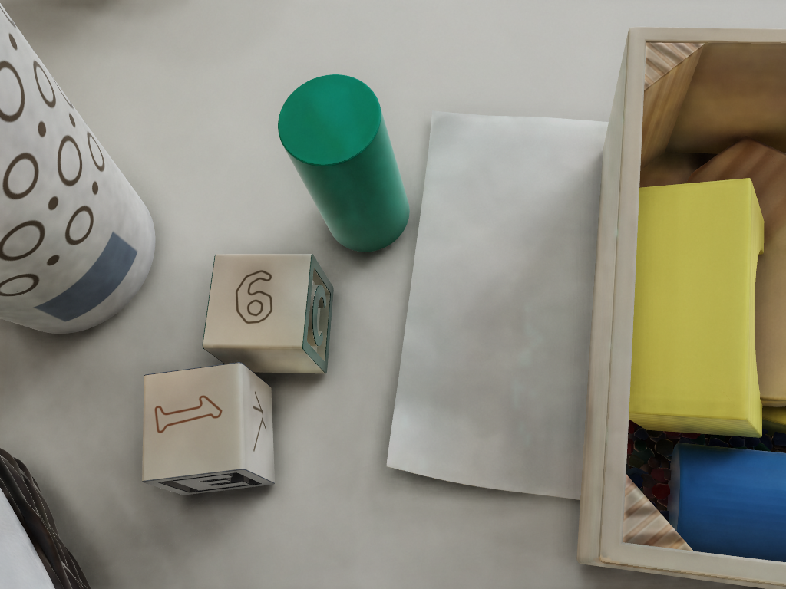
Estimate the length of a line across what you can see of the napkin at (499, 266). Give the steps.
True size ≈ 12.4 cm
Endpoints: (483, 487), (510, 116)
Size in the image = √((510 − 483)² + (487 − 116)²) = 372 px
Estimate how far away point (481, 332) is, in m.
0.24
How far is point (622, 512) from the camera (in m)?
0.16
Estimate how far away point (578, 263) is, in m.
0.25
